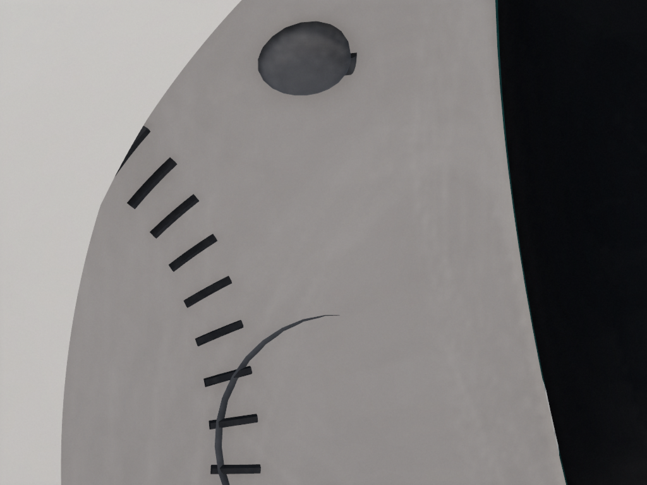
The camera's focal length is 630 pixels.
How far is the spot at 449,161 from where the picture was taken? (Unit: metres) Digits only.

0.114

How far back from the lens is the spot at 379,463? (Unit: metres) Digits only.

0.121

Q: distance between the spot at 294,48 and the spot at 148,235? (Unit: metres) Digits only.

0.042

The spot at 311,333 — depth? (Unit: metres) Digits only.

0.127

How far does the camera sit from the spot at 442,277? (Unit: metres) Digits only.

0.122

